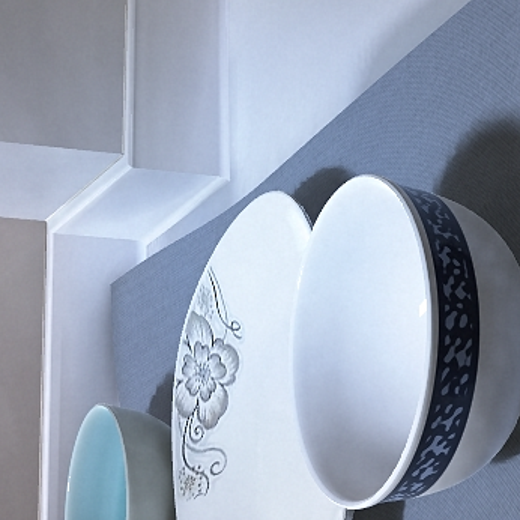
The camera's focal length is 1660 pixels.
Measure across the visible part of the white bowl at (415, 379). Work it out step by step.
Real size: about 10.6 cm
Edges: (414, 188), (414, 497)
Apparent size = 497 - 188 = 309 px
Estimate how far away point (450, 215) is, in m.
0.57
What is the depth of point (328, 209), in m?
0.63
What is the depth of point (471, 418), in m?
0.55
